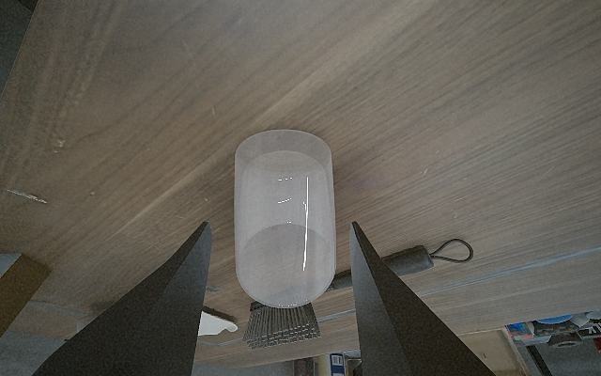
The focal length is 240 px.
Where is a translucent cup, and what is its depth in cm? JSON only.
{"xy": [299, 198], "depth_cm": 12.5}
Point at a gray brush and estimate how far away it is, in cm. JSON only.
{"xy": [268, 326], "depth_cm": 35.3}
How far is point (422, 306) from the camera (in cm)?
8.0
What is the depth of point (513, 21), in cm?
12.0
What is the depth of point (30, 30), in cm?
12.3
